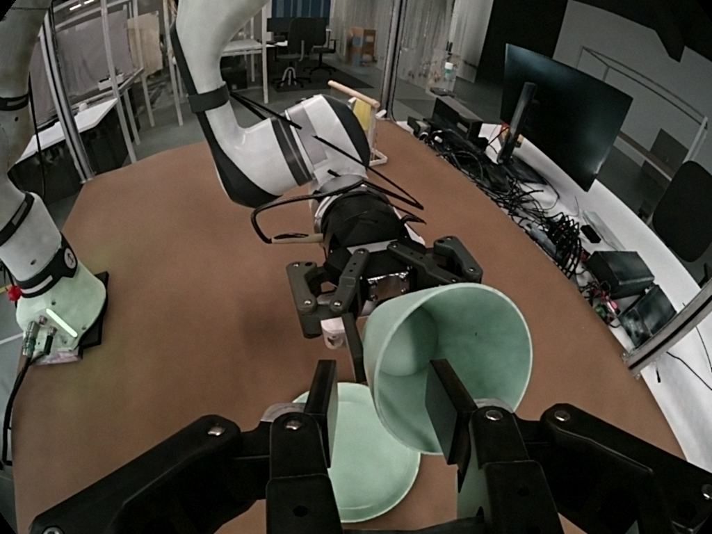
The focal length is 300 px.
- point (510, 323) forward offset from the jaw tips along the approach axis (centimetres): 1.3
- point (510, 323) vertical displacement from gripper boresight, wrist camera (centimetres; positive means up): +1.8
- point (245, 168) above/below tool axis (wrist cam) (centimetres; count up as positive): +12.4
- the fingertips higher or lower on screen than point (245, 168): lower
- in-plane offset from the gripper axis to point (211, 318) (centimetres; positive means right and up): -24.1, -8.4
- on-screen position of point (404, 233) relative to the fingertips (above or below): above
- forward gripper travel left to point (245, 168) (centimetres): 21.1
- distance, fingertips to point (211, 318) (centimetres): 40.5
